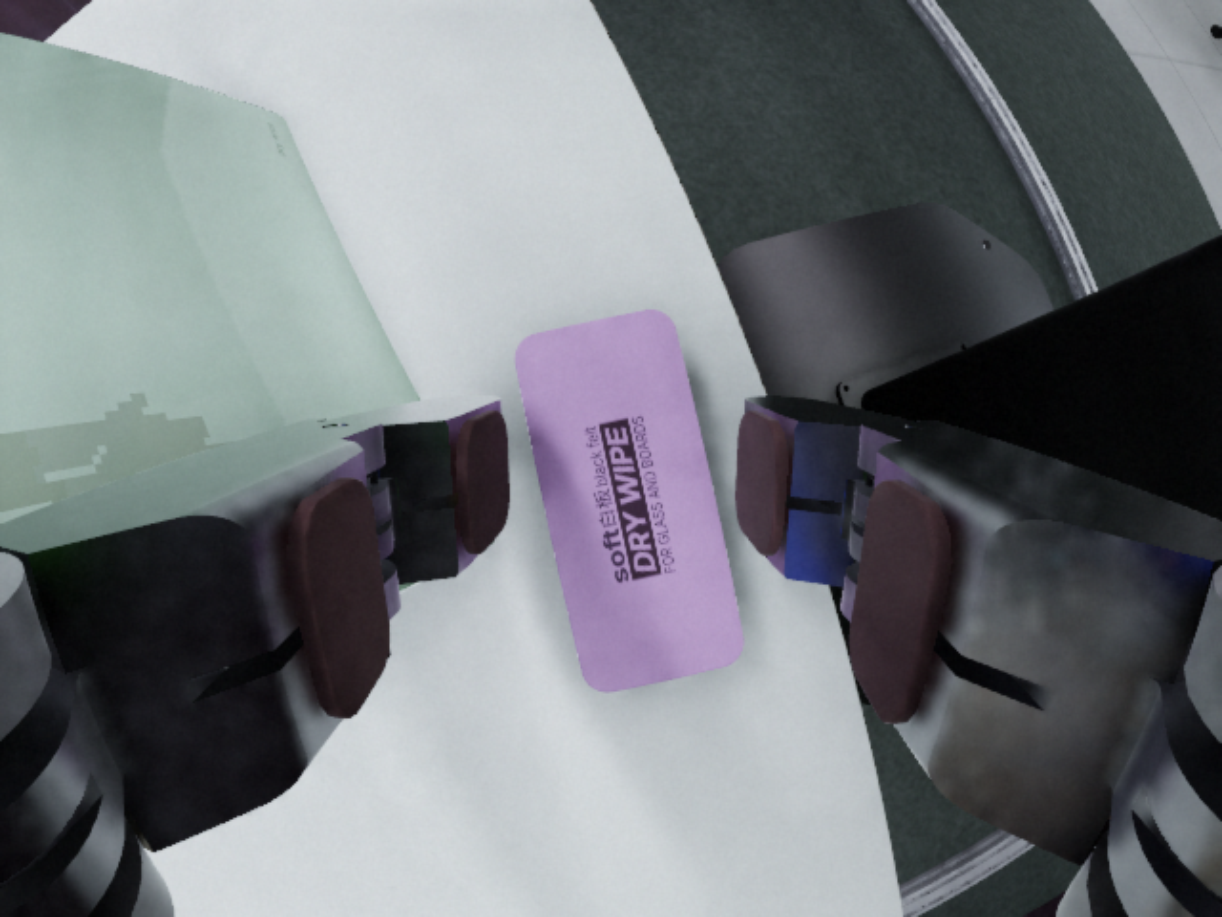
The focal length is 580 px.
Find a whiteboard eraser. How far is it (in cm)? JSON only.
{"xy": [646, 614], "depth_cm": 16.1}
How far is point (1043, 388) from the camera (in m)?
0.282
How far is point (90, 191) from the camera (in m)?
0.103
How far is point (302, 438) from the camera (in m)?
0.084
